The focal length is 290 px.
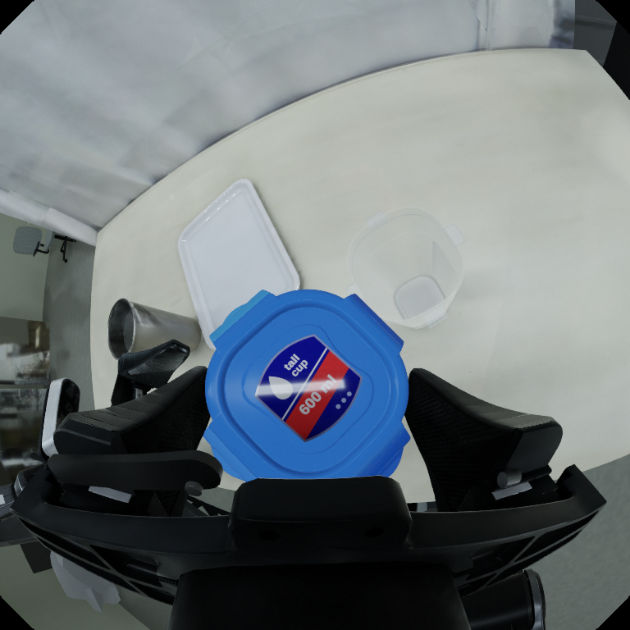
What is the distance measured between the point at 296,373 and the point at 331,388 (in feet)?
0.052

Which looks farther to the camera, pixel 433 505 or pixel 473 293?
pixel 433 505

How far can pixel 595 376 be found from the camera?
0.228 m

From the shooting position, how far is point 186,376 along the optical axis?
0.104m

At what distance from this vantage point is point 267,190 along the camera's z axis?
0.448 meters

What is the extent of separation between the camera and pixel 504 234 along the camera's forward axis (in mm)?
296

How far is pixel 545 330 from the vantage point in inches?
10.46

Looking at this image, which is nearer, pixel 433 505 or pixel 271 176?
pixel 271 176

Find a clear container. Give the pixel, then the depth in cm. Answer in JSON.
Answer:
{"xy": [408, 244], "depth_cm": 24.3}

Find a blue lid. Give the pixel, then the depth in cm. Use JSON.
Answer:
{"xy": [348, 390], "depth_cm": 11.7}

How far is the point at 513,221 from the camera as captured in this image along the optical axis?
291mm

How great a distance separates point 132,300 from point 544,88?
925 mm

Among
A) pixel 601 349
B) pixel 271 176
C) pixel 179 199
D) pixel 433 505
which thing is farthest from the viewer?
pixel 433 505

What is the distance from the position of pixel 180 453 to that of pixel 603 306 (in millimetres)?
423

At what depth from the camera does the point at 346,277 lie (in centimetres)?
37.6

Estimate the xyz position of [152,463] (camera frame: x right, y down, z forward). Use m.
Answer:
(-0.029, 0.027, 0.042)

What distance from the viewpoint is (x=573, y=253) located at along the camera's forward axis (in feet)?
0.832

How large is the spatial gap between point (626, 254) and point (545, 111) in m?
0.244

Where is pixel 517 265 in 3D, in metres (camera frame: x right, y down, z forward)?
(0.242, -0.059, 0.287)
